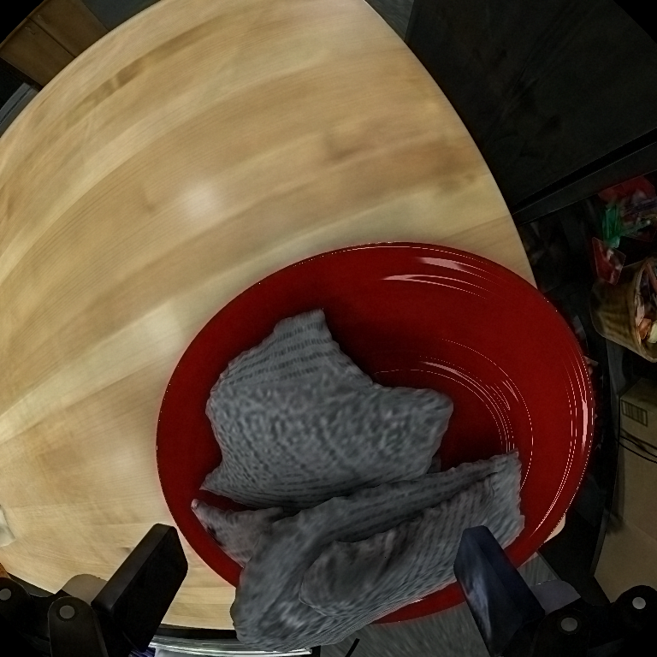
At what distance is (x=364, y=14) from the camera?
0.13 meters

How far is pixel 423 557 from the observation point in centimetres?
9.6

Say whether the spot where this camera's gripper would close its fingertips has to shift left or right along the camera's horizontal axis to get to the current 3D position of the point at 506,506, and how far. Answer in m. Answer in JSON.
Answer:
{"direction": "right", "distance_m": 0.099}

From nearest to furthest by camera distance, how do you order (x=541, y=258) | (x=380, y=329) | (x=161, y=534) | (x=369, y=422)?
(x=161, y=534) → (x=369, y=422) → (x=380, y=329) → (x=541, y=258)

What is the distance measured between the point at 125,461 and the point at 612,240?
610 mm

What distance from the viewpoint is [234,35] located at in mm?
132

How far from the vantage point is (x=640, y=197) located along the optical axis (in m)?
0.25

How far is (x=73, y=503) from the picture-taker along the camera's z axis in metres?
0.17

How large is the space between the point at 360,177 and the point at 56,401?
10.45 inches

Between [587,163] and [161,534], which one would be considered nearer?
[161,534]

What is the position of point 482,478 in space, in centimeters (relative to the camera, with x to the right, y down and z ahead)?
(7.6, 7.4, 12.1)

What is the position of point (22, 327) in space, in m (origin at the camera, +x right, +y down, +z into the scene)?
(-0.252, -0.001, 0.155)

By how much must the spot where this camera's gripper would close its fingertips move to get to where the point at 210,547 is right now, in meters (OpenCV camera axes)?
(-0.071, 0.069, 0.062)

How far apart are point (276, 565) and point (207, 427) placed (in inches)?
2.99

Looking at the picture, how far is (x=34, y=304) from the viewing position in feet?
0.50

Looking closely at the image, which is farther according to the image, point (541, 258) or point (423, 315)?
point (541, 258)

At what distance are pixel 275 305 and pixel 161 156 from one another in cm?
12.5

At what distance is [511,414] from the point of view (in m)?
0.15

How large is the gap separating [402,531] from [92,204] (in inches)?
10.08

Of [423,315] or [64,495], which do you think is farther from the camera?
[64,495]

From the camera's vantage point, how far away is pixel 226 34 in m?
0.13

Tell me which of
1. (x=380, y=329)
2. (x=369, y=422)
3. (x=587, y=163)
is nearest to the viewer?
(x=369, y=422)

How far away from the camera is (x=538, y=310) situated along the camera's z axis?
122mm

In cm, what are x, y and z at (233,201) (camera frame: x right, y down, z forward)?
(-5.0, -6.8, 14.4)

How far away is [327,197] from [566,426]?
190 millimetres

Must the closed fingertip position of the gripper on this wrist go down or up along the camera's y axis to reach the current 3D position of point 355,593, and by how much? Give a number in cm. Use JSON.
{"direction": "down", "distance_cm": 3.5}

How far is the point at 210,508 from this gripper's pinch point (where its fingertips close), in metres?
0.07
